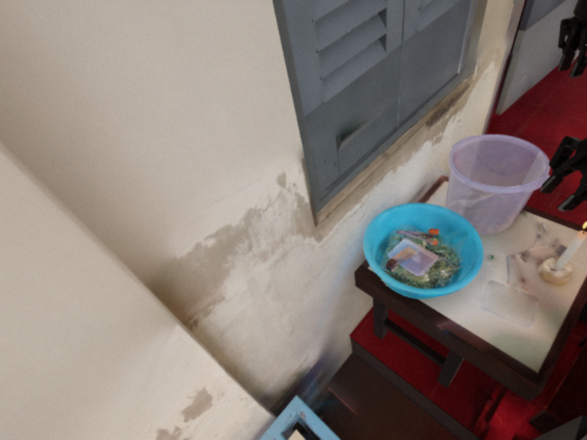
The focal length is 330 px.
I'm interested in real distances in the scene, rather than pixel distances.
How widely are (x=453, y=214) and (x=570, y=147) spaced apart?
0.799 feet

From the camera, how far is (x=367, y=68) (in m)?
0.605

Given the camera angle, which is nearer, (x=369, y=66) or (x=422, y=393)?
(x=369, y=66)

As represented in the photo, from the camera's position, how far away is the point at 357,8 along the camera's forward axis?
0.536 meters

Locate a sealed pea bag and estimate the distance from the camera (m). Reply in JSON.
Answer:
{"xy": [425, 279], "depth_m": 0.715}

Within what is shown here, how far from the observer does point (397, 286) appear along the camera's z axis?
0.675 meters

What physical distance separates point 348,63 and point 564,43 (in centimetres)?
57.0

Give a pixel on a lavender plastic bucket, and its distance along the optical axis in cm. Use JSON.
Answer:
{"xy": [495, 202], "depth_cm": 73.1}

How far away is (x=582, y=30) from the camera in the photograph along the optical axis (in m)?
0.695

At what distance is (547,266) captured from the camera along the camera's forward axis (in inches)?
28.24

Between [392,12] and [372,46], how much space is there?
6.1 centimetres

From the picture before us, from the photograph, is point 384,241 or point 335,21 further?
point 384,241

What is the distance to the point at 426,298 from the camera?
2.359ft

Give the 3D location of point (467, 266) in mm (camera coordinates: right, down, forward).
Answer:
(376, 100, 714)

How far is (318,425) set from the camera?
2.443ft

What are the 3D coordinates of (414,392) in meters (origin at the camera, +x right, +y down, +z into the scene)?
(0.385, 0.547, 1.050)

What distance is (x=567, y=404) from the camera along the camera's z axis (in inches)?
29.33

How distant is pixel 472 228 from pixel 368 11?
49.1cm

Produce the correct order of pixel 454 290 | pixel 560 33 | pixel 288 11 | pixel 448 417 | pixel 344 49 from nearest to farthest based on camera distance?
1. pixel 288 11
2. pixel 344 49
3. pixel 454 290
4. pixel 560 33
5. pixel 448 417

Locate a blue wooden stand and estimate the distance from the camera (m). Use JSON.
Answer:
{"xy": [303, 410], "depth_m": 0.771}

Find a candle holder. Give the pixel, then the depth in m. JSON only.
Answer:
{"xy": [558, 273], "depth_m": 0.709}
